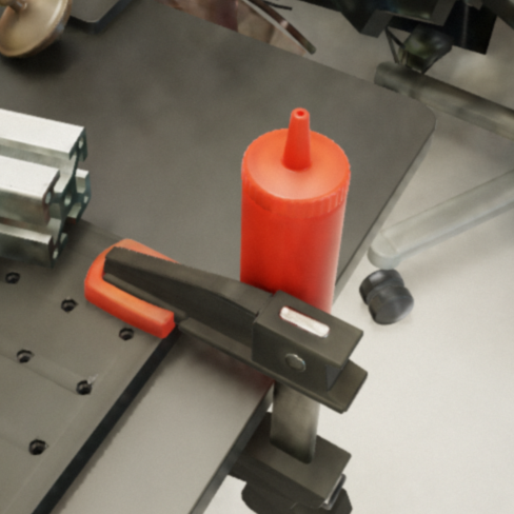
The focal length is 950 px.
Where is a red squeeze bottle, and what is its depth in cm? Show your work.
Location: (298, 175)
Opposite edges: (241, 200), (344, 215)
Apparent span = √((344 − 241)² + (215 − 200)²) = 104 px
Real span ≈ 3.4 cm
Depth = focal length × real span / apparent span = 950 × 3.4 / 104 = 31.1 cm
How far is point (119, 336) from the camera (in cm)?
34.4
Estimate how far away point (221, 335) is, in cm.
33.5
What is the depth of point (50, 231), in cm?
35.9
